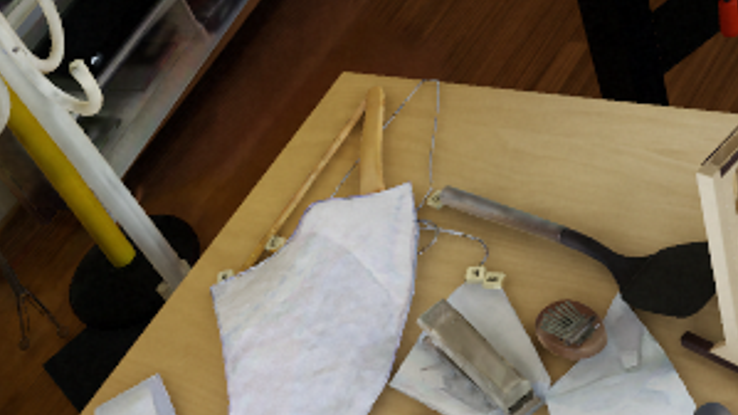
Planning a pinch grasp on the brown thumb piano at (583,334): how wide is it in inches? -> About 2.6 inches.
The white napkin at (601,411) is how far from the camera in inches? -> The depth is 34.4 inches.
